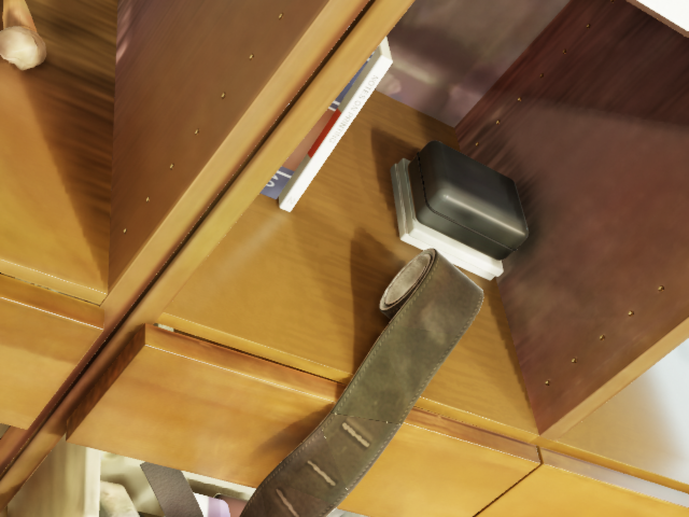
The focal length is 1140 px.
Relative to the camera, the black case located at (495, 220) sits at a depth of 967 millimeters.
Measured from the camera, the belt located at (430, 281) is 844 millimeters away.
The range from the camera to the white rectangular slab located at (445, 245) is 975 millimeters.
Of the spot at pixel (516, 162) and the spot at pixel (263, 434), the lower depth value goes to the spot at pixel (263, 434).
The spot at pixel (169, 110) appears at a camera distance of 747 millimeters.
